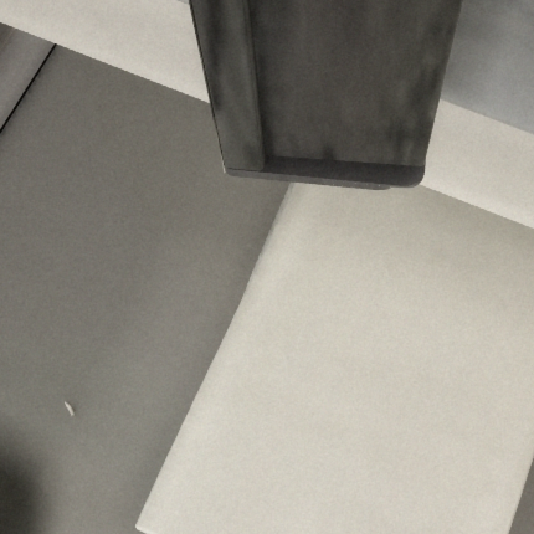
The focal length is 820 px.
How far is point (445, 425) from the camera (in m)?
0.26
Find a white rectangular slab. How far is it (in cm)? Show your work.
Pixel: (364, 354)
Endpoints: (223, 338), (532, 458)
Size in pixels = sqrt((532 - 223)**2 + (458 - 338)**2) = 331 px
True size ~ 10.7 cm
Distance from the camera = focal length * true size / size in pixels = 820 * 10.7 / 331 = 26.5 cm
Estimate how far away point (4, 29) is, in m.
0.35
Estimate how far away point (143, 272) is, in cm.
32.9
